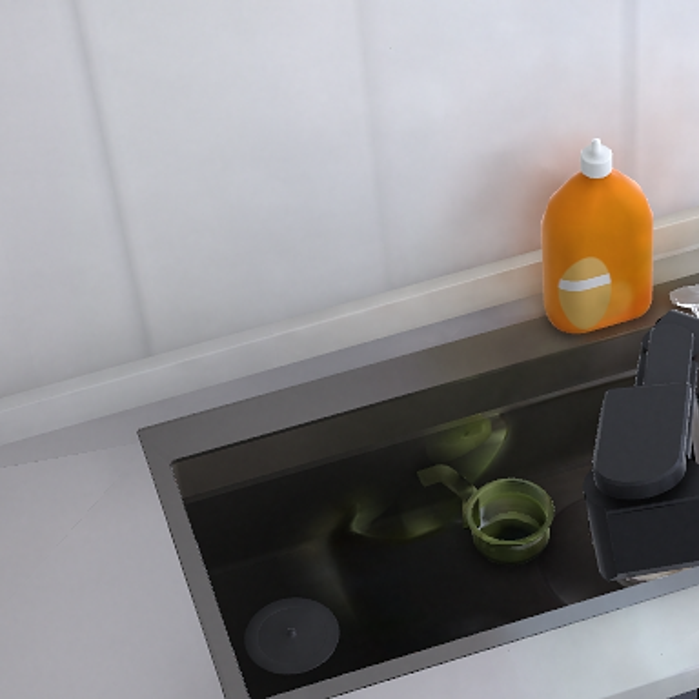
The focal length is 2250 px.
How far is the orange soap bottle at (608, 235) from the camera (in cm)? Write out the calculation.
Actual size ~ 13.1 cm
Edge pixels: (541, 235), (653, 235)
Apparent size = 653 - 541 = 112 px
Distance = focal length * actual size / apparent size = 2250 * 13.1 / 112 = 263.2 cm
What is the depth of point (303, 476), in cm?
264.5
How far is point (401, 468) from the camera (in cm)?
269.5
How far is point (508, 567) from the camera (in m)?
2.688
